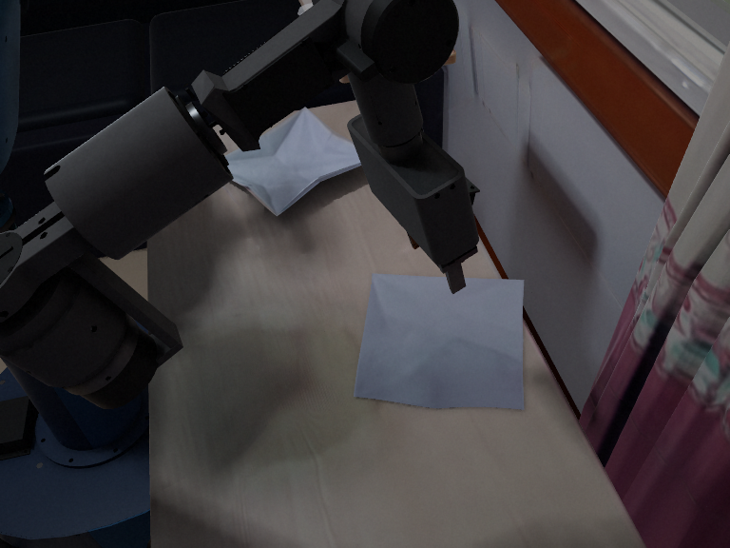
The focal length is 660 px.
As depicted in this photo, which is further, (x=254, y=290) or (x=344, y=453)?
(x=254, y=290)

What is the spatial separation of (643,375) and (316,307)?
1.430ft

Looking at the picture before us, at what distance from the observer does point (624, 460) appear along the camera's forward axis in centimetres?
90.2

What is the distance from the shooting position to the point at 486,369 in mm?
822

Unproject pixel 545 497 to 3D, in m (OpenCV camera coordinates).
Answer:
(0.194, 0.240, 0.706)

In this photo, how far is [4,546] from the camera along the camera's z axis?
4.187 feet

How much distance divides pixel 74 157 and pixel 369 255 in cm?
61.0

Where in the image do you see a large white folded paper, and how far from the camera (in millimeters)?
(311, 160), 1134 millimeters

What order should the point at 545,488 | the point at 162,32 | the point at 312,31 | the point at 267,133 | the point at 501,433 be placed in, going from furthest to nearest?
the point at 162,32 → the point at 267,133 → the point at 501,433 → the point at 545,488 → the point at 312,31

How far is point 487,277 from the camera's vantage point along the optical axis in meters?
0.934

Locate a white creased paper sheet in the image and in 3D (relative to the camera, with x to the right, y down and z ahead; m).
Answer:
(475, 323), at (0.147, 0.066, 0.874)

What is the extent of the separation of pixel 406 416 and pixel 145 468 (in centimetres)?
72.6

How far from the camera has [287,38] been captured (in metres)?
0.413

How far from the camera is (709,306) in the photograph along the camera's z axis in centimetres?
68.3

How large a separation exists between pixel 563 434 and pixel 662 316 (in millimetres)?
176

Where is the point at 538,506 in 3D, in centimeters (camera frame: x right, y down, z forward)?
(18.5, 24.7, 69.9)

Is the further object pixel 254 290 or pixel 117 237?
pixel 254 290

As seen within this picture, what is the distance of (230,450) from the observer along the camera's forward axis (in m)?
0.769

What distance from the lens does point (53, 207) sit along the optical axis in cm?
42.9
